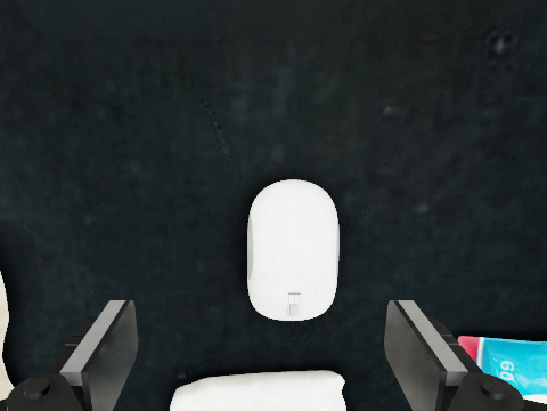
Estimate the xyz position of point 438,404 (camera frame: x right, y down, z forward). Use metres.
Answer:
(0.041, 0.049, 0.098)

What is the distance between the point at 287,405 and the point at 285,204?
15.4cm

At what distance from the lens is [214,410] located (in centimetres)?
28.3

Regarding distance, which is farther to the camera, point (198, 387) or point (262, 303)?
point (198, 387)

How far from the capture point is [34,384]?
0.273 ft

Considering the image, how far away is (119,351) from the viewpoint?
0.113 meters

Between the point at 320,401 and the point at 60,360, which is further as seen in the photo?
the point at 320,401

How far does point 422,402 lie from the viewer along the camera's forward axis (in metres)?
0.106

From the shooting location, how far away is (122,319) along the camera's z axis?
0.116m

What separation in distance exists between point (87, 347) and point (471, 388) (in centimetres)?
9.4

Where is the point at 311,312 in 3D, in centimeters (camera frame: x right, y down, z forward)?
(2.5, 7.2, 26.2)

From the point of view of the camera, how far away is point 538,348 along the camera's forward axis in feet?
0.933

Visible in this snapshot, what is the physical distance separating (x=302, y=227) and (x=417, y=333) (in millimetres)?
131

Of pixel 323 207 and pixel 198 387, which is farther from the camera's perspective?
pixel 198 387

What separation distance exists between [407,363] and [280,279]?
0.428 ft

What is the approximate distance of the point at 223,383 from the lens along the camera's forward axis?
0.940 feet

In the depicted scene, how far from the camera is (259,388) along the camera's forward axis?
11.15 inches
